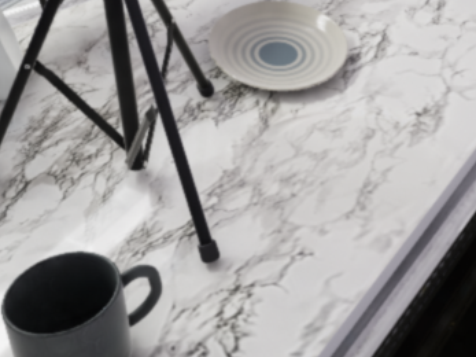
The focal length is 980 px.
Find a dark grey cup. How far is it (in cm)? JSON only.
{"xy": [44, 317], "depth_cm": 85.9}
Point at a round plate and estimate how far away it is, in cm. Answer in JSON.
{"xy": [290, 47], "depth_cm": 128.0}
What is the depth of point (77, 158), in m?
1.091
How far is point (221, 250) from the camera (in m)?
0.966
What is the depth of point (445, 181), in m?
1.056
